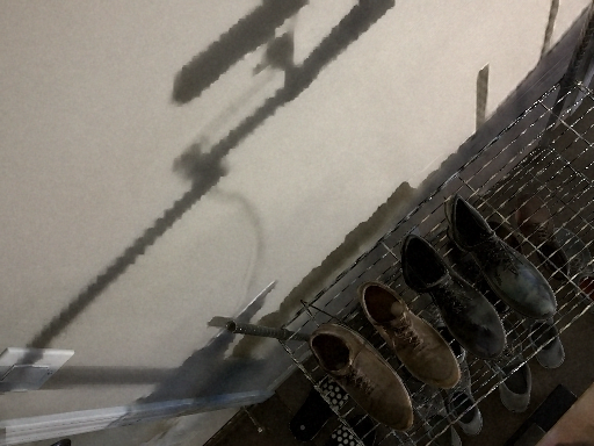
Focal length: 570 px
In the real scene, the brown shoe @ (360, 368) and the black shoe @ (482, 324) are separated by 26.5 centimeters, point to point.
In the real scene, point (34, 228) and point (69, 288) are separated by 13.9 centimeters, point to point.
In the real scene, point (472, 340) and point (241, 440) are separated by 104.8 centimeters, point to point.
In the real scene, point (500, 119) and point (544, 218) are separated by 36.4 centimeters, point to point.
Relative to the camera, the black shoe @ (482, 324) sits at a depth of 114.5 centimeters.
The brown shoe @ (360, 368) has a depth from the camera of 119.4 centimeters.
Measured from the camera, point (500, 119) is 139.5 centimeters away.
